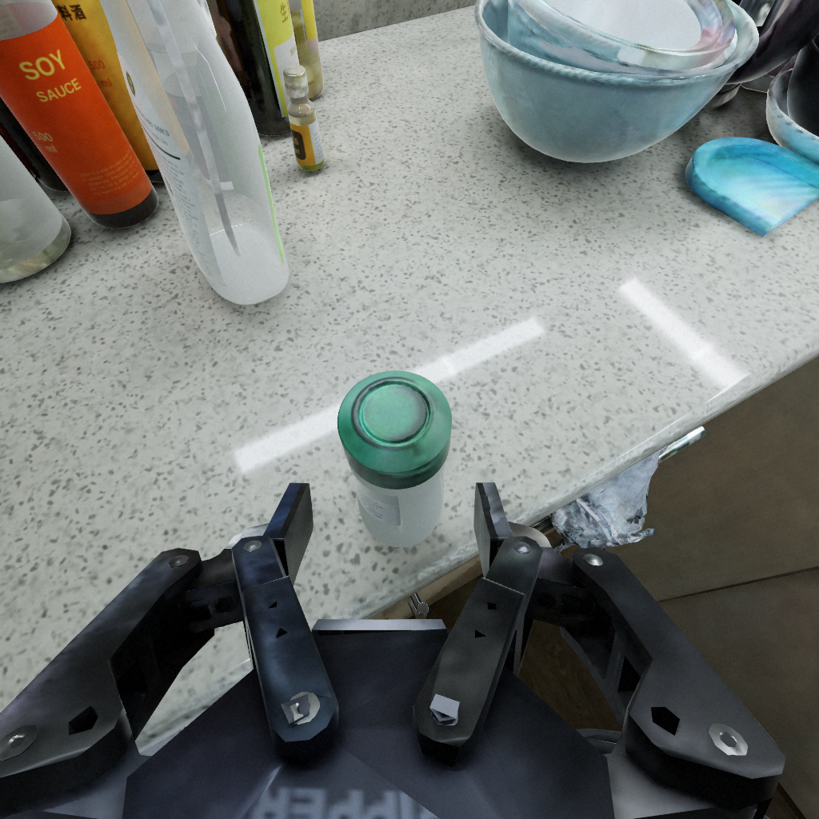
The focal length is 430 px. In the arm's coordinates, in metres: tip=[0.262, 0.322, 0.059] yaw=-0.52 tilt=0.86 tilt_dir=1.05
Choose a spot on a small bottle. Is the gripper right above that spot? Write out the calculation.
Small bottle: at (313, 145)
Spot straight below the gripper: (398, 535)
Error right in the picture ≈ -0.080 m
Error up in the picture ≈ 0.338 m
Picture right, in the arm's axes = (cos(yaw), sin(yaw)) = (cos(-0.52), sin(-0.52)) = (0.868, -0.497)
Picture up, in the arm's axes = (-sin(yaw), cos(yaw)) = (0.497, 0.868)
Move = error right * picture right + error up * picture up = -0.080 * (0.868, -0.497) + 0.338 * (0.497, 0.868) = (0.099, 0.333) m
New position = tip + move = (0.262, 0.322) + (0.099, 0.333) = (0.361, 0.655) m
Length of the move = sqrt(0.099^2 + 0.333^2) = 0.347 m
Lined up (within 0.02 m)? 0.347 >= 0.02, so no
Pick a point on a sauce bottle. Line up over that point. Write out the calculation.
Sauce bottle: at (73, 128)
Spot straight below the gripper: (398, 535)
Error right in the picture ≈ -0.226 m
Error up in the picture ≈ 0.260 m
Picture right, in the arm's axes = (cos(yaw), sin(yaw)) = (cos(-0.52), sin(-0.52)) = (0.868, -0.497)
Picture up, in the arm's axes = (-sin(yaw), cos(yaw)) = (0.497, 0.868)
Move = error right * picture right + error up * picture up = -0.226 * (0.868, -0.497) + 0.260 * (0.497, 0.868) = (-0.067, 0.338) m
New position = tip + move = (0.262, 0.322) + (-0.067, 0.338) = (0.195, 0.660) m
Length of the move = sqrt((-0.067)^2 + 0.338^2) = 0.345 m
Lined up to begin with (within 0.02 m)? 0.345 >= 0.02, so no
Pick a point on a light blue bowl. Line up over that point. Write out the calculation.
Light blue bowl: at (660, 107)
Spot straight below the gripper: (398, 535)
Error right in the picture ≈ 0.191 m
Error up in the picture ≈ 0.291 m
Picture right, in the arm's axes = (cos(yaw), sin(yaw)) = (cos(-0.52), sin(-0.52)) = (0.868, -0.497)
Picture up, in the arm's axes = (-sin(yaw), cos(yaw)) = (0.497, 0.868)
Move = error right * picture right + error up * picture up = 0.191 * (0.868, -0.497) + 0.291 * (0.497, 0.868) = (0.310, 0.158) m
New position = tip + move = (0.262, 0.322) + (0.310, 0.158) = (0.572, 0.480) m
Length of the move = sqrt(0.310^2 + 0.158^2) = 0.348 m
Lined up to begin with (within 0.02 m)? 0.348 >= 0.02, so no
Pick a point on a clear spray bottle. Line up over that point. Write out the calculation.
Clear spray bottle: at (186, 131)
Spot straight below the gripper: (398, 535)
Error right in the picture ≈ -0.109 m
Error up in the picture ≈ 0.180 m
Picture right, in the arm's axes = (cos(yaw), sin(yaw)) = (cos(-0.52), sin(-0.52)) = (0.868, -0.497)
Picture up, in the arm's axes = (-sin(yaw), cos(yaw)) = (0.497, 0.868)
Move = error right * picture right + error up * picture up = -0.109 * (0.868, -0.497) + 0.180 * (0.497, 0.868) = (-0.005, 0.210) m
New position = tip + move = (0.262, 0.322) + (-0.005, 0.210) = (0.257, 0.532) m
Length of the move = sqrt((-0.005)^2 + 0.210^2) = 0.210 m
Lined up to begin with (within 0.02 m)? 0.210 >= 0.02, so no
